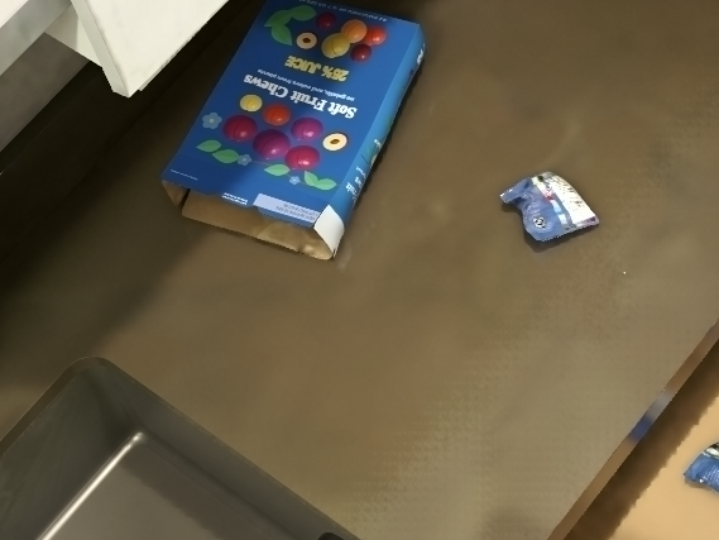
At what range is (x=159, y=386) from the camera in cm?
173.4

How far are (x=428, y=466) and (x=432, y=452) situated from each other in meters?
0.014

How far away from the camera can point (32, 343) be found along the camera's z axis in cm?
178.3

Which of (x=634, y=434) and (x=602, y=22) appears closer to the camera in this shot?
(x=634, y=434)

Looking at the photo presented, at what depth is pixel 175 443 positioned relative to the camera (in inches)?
73.78

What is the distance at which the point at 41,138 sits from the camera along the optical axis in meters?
1.787

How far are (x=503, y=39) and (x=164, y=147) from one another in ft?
1.190

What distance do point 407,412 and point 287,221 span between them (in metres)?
0.245

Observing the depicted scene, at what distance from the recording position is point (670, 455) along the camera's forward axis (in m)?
1.792

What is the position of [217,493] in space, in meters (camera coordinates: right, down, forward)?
(-0.144, 0.228, 1.872)

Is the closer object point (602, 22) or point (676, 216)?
point (676, 216)

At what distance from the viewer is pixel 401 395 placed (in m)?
1.687

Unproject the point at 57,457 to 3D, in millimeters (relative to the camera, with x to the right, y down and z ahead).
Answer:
(-302, 187, 1835)

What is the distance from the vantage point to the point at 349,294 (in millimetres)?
1751

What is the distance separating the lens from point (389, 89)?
179.4 centimetres

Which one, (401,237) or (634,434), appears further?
(401,237)

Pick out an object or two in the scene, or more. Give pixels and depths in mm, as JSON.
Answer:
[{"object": "blue wrapped snack", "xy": [549, 206], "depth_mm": 1742}]

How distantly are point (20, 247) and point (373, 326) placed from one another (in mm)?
380
